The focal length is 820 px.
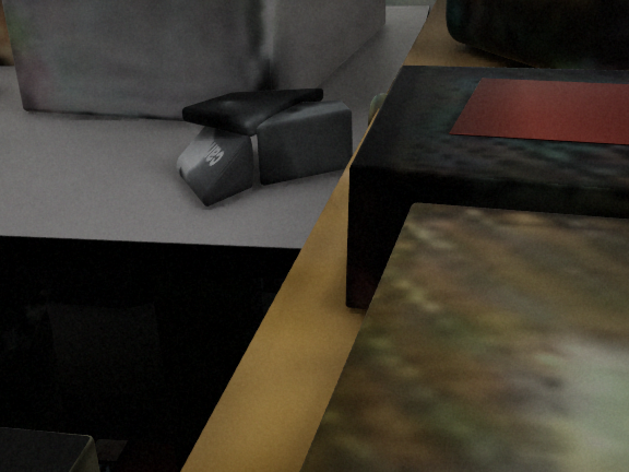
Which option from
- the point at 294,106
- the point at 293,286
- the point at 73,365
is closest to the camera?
the point at 293,286

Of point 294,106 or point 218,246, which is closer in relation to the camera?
point 218,246

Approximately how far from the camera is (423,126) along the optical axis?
24.5 cm

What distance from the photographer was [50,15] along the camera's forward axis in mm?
737

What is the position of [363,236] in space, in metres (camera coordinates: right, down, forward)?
(0.013, 0.000, 0.224)

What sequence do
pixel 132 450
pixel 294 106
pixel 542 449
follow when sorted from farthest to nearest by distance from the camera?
1. pixel 132 450
2. pixel 294 106
3. pixel 542 449

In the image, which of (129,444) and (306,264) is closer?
(306,264)

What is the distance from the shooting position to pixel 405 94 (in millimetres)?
276

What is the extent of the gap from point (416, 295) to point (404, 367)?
0.078ft

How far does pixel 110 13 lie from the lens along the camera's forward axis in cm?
71.8

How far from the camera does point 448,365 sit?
133mm

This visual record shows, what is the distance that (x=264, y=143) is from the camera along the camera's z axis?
585mm

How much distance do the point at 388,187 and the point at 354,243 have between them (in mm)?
20

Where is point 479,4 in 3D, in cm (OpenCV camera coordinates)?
(9.6, -13.4, 47.7)

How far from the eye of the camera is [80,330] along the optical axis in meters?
1.702

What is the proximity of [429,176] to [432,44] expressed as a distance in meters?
0.343

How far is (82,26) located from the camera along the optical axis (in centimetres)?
73.2

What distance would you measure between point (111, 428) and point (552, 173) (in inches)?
51.80

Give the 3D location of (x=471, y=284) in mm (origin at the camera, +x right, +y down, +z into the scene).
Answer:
(30, 9, 158)

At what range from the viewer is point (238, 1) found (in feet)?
2.227

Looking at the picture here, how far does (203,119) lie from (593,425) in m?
0.510

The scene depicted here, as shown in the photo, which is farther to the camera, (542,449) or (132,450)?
(132,450)

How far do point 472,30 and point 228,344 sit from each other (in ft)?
1.081
